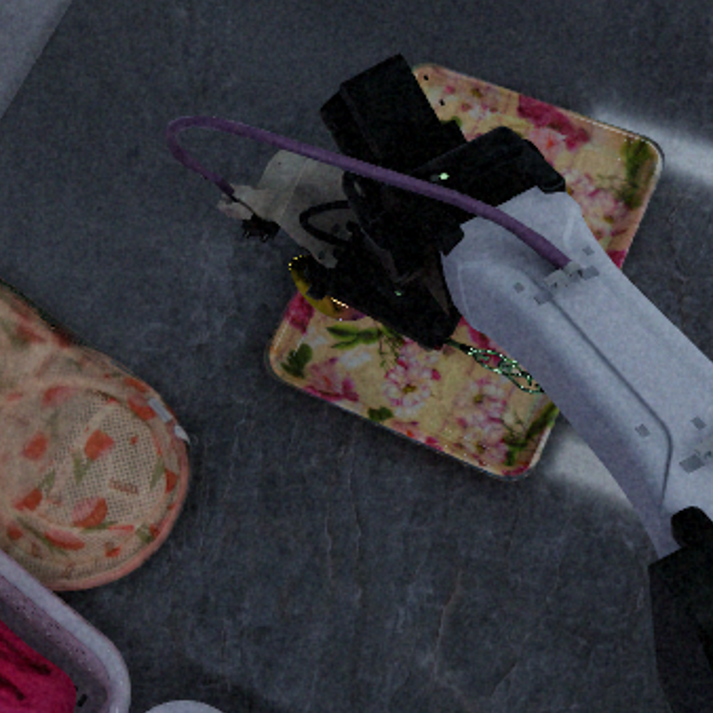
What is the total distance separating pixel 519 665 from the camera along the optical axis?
76.9cm

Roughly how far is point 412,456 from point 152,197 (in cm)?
30.9

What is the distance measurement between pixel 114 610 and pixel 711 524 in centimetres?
52.8

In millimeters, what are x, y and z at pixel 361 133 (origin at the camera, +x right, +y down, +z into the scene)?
(2, -121, 584)

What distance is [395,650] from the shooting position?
77.4 centimetres

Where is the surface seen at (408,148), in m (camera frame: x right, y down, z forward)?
(0.026, -0.109, 0.565)

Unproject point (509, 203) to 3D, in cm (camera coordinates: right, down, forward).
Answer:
(6.7, -6.9, 48.9)

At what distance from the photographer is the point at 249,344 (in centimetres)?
84.8

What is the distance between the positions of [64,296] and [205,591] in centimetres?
27.0

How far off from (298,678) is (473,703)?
0.402ft

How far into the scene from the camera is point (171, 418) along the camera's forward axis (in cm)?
80.9

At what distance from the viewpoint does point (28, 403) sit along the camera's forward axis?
0.806 metres

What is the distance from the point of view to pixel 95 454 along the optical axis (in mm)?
789

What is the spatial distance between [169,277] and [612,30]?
0.424 meters

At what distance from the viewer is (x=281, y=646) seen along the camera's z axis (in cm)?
77.7

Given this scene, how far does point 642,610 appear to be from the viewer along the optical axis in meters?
0.778

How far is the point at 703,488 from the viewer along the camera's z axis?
38.4 centimetres
